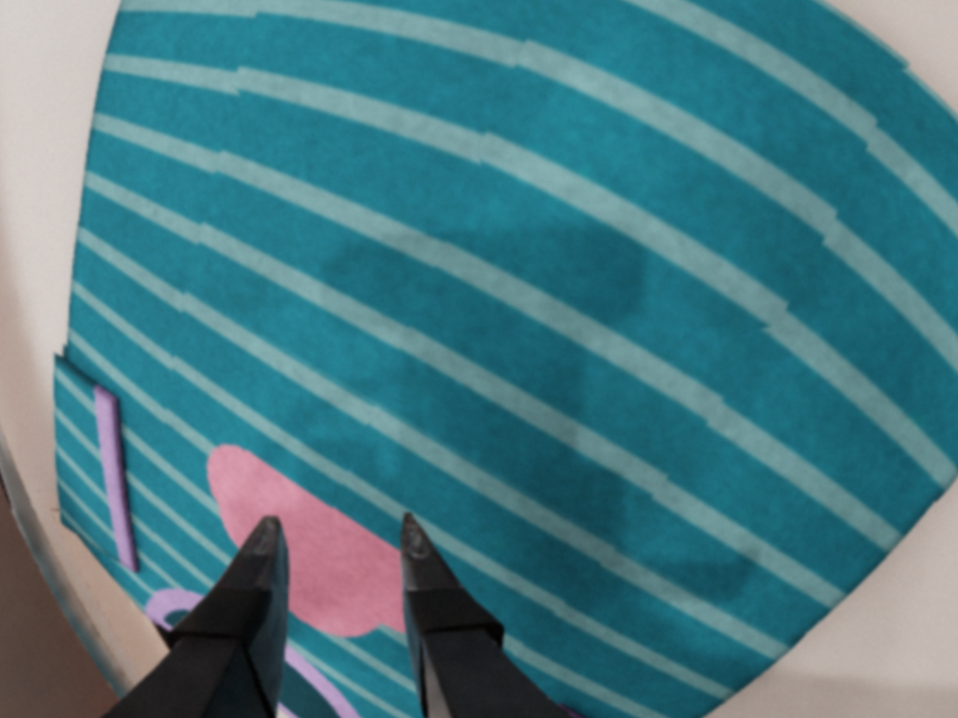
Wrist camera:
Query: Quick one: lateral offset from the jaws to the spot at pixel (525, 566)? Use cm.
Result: Just about 5 centimetres to the right.
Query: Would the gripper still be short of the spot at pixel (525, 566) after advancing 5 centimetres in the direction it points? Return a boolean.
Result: False
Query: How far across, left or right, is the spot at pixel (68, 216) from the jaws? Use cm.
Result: 14 centimetres to the left, approximately.
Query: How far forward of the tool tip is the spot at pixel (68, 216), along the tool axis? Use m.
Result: It's 0.14 metres.
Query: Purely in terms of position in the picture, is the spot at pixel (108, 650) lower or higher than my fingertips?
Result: The spot at pixel (108, 650) is lower in the picture.
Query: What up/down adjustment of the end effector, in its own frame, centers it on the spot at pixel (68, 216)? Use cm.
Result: Go 5 centimetres up.
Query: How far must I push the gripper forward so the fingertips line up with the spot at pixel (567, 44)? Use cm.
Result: Around 5 centimetres to go.
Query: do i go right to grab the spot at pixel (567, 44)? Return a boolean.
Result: True
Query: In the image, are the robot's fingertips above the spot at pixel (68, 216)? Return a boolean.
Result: False.
